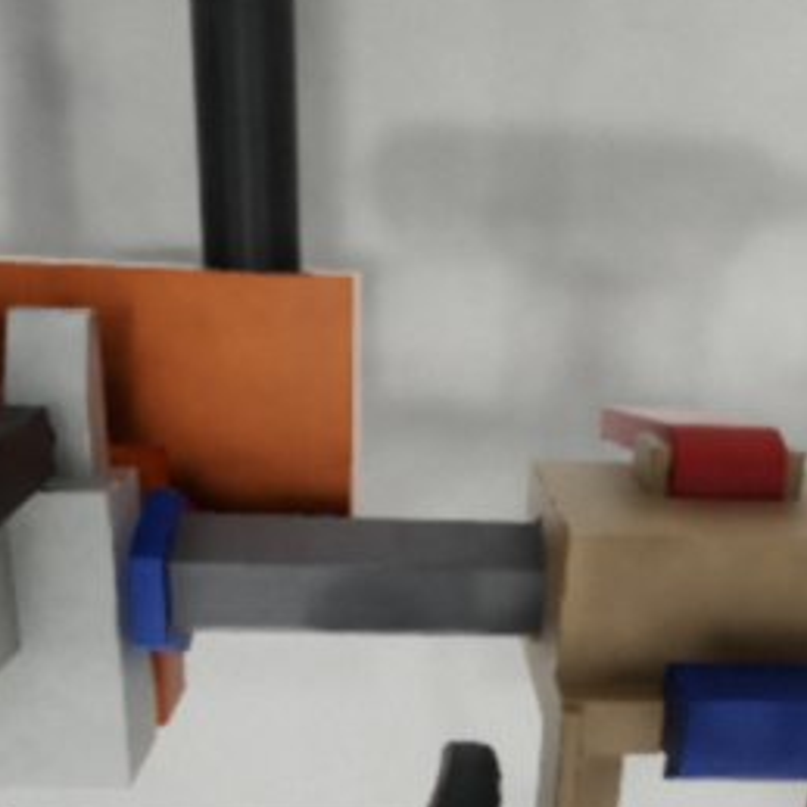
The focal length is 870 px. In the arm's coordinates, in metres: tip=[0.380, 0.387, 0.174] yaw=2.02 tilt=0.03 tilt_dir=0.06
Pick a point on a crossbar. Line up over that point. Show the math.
Crossbar: pixel (400, 565)
Going straight down, the gripper lands at: (577, 527)
Gap right in the image ~ -0.045 m
Gap up in the image ~ 0.028 m (measured in the arm's xy plane; from this camera angle, the point appears below the landing spot)
Image right, in the arm's axes = (cos(yaw), sin(yaw)) = (cos(2.02), sin(2.02)) = (-0.434, 0.901)
Image up, in the arm's axes = (-sin(yaw), cos(yaw)) = (-0.901, -0.434)
Move = gap right * image right + gap up * image up = -0.045 * (-0.434, 0.901) + 0.028 * (-0.901, -0.434) = (-0.006, -0.053) m
New position = tip + move = (0.380, 0.387) + (-0.006, -0.053) = (0.374, 0.334) m
Length of the move = sqrt((-0.006)**2 + (-0.053)**2) = 0.053 m
Lined up already (within 0.02 m)? 0.053 >= 0.02, so no
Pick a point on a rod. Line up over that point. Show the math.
Rod: pixel (232, 26)
Going straight down, the gripper lands at: (577, 527)
Gap right in the image ~ -0.070 m
Gap up in the image ~ 0.098 m
Image right, in the arm's axes = (cos(yaw), sin(yaw)) = (cos(2.02), sin(2.02)) = (-0.434, 0.901)
Image up, in the arm's axes = (-sin(yaw), cos(yaw)) = (-0.901, -0.434)
Move = gap right * image right + gap up * image up = -0.070 * (-0.434, 0.901) + 0.098 * (-0.901, -0.434) = (-0.058, -0.106) m
New position = tip + move = (0.380, 0.387) + (-0.058, -0.106) = (0.322, 0.281) m
Length of the move = sqrt((-0.058)**2 + (-0.106)**2) = 0.121 m
Lined up already (within 0.02 m)? 0.121 >= 0.02, so no
